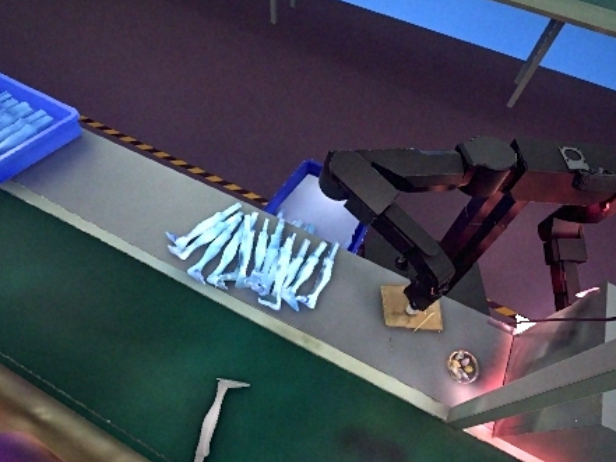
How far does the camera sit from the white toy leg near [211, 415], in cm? 87.5
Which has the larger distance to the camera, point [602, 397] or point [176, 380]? point [176, 380]
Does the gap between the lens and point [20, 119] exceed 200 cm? No.
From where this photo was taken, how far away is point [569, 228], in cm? 120.4
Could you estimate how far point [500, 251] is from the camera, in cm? 222.3
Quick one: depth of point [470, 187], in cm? 89.4
